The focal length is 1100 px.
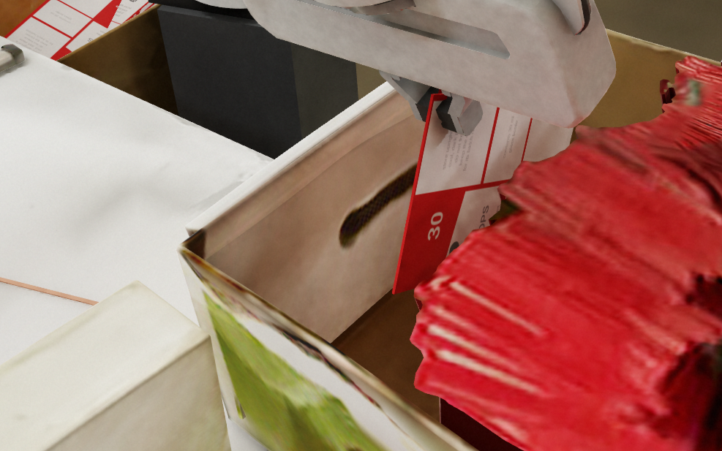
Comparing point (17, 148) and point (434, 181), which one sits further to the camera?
point (17, 148)

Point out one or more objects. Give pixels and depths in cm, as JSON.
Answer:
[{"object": "thin orange strip", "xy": [88, 301], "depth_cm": 74.6}]

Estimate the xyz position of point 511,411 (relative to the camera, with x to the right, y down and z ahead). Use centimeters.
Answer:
(6.0, 7.3, 43.3)

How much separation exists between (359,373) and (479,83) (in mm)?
141

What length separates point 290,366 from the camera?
539mm

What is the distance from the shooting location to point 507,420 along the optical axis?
0.430 m

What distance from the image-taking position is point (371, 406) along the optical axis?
49.6cm

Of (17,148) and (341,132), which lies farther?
(17,148)

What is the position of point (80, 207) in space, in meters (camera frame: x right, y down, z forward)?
(-0.210, -0.014, 0.826)

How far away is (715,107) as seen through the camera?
1.897 ft

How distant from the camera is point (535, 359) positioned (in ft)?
1.485

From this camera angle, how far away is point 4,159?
34.55 inches

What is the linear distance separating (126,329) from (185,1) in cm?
57.1

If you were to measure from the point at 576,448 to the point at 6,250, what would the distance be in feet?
1.673

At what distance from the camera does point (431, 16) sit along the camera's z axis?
1.585ft

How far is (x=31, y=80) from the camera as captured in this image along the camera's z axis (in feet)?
3.160

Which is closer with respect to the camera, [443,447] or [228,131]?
[443,447]

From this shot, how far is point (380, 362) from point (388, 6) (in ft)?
0.900
